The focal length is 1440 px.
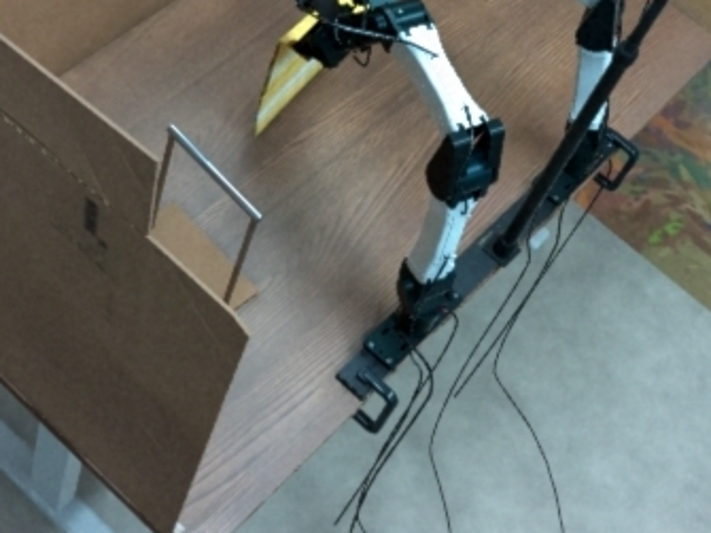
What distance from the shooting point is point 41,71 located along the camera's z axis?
1.553 metres

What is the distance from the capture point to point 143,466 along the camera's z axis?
2.063 metres

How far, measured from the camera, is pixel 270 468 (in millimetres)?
2269

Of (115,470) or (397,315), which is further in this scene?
(397,315)

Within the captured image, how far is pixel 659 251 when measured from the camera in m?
3.558

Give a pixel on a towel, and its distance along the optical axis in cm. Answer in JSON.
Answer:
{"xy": [274, 94], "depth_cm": 255.7}

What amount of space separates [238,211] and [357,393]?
39.3 centimetres

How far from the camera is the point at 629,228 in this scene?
3575 mm

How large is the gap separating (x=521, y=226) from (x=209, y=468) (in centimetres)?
68.0

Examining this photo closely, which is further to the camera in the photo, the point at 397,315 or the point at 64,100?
the point at 397,315

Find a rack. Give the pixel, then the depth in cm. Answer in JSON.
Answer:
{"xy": [196, 245], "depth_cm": 242.7}

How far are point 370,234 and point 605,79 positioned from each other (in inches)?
22.52

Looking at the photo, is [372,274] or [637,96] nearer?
[372,274]

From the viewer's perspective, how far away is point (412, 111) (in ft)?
8.889

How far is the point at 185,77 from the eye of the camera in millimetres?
2618

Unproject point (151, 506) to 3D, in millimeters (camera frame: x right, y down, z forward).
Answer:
(-301, 353, 2135)

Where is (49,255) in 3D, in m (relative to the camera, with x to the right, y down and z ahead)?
(-0.393, -0.014, 1.840)

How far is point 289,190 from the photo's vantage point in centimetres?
254.8

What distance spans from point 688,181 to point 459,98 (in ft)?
4.608
